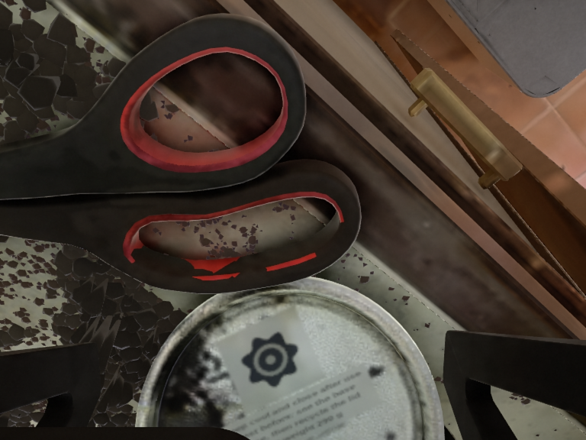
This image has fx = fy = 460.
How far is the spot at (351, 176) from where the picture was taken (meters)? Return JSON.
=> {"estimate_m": 0.129}
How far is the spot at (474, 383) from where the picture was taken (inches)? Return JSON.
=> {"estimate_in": 4.0}
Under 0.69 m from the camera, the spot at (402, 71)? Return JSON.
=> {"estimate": false}
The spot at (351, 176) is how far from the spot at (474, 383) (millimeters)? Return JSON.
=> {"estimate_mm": 61}
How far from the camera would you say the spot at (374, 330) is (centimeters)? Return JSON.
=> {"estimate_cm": 14.3}
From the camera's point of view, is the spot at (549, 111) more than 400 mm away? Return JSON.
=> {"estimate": true}
